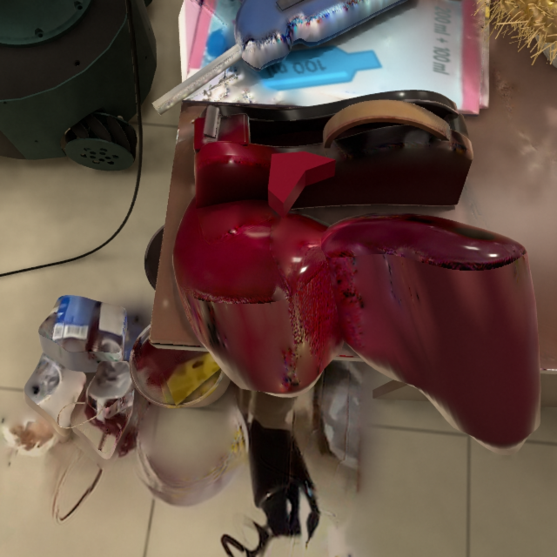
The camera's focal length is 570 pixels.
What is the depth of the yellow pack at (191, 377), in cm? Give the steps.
Physical size ≈ 4.9 cm
Edges: (181, 362), (198, 387)
Size in the image = sqrt((198 - 181)^2 + (387 - 362)^2) = 30 px
Distance = focal length * physical size / size in the image = 570 * 4.9 / 30 = 93.1 cm
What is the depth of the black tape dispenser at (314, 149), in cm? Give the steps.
Physical size ≈ 18.4 cm
Edges: (195, 153), (471, 146)
Size in the image = sqrt((471 - 195)^2 + (153 - 146)^2) = 276 px
Distance = focal length * physical size / size in the image = 570 * 18.4 / 276 = 38.0 cm
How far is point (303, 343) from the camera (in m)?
0.386
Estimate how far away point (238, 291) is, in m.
0.377
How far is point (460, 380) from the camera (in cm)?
37.3
